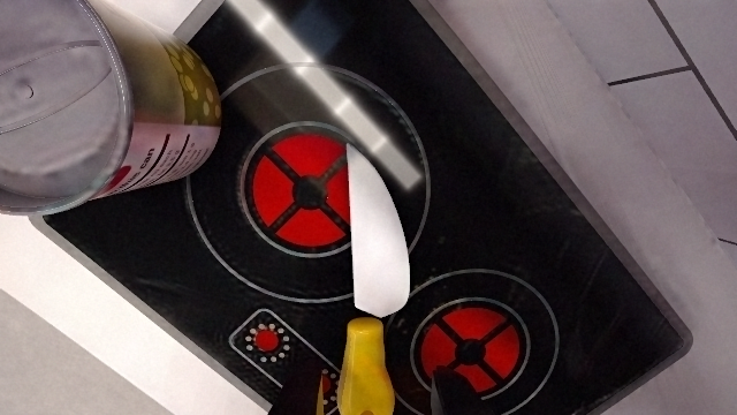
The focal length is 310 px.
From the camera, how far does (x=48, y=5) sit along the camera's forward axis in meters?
0.078

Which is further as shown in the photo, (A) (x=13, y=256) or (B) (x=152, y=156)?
(A) (x=13, y=256)

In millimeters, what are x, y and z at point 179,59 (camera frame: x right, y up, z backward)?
(-64, 50, -104)

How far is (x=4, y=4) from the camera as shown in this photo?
3.06 inches

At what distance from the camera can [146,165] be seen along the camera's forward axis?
95 mm

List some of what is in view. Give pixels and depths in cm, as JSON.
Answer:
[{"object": "knife", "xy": [379, 261], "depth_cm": 13.9}]

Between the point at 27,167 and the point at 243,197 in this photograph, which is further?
the point at 243,197

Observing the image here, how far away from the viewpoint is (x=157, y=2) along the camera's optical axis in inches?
4.95

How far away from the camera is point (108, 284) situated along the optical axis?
14.6 cm

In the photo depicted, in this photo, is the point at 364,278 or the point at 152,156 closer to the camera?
the point at 152,156

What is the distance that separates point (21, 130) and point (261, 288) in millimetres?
97

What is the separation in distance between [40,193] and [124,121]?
0.040 meters

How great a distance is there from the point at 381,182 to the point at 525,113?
72mm

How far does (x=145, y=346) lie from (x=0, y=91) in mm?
131

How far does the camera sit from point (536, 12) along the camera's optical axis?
129mm

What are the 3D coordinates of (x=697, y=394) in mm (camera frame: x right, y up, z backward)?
(185, -105, -174)

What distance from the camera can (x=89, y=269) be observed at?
0.144 meters

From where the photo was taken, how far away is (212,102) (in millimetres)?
121
